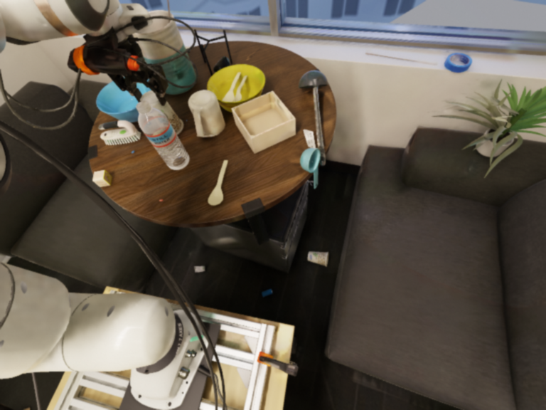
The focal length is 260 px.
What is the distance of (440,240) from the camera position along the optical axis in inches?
46.89

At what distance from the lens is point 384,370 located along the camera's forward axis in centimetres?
100.3

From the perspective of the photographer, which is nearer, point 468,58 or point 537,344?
point 537,344

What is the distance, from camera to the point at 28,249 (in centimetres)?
140.0

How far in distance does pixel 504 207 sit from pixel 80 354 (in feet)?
5.151

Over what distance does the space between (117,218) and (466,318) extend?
1288 mm

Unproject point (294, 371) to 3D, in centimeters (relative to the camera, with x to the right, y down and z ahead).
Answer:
(5.2, 39.6, 61.4)

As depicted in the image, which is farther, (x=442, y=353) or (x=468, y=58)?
(x=468, y=58)

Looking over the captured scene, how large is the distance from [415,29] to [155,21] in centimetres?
114.6

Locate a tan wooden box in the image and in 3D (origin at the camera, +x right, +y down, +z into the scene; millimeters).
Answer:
[252,121], at (-60, -248, 769)

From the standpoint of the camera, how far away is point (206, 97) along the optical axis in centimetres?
69.5

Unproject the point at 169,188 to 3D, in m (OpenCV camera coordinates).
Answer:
(-0.274, -0.042, 0.684)

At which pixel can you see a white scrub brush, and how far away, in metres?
[127,132], 0.762 metres

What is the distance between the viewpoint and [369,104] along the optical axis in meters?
1.335

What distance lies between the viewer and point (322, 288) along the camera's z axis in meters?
1.504

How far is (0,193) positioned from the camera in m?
0.205

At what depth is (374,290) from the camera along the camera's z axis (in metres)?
1.135

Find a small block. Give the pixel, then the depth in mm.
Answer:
(103, 174), 688 mm

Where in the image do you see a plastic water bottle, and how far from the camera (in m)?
(175, 148), 0.646 m

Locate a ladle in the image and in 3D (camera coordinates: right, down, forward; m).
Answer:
(312, 77), at (0.113, -0.364, 0.742)

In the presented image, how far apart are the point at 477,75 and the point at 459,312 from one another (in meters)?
0.977

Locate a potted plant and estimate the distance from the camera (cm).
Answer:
(534,107), 97.9 cm

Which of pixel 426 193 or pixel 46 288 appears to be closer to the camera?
pixel 46 288
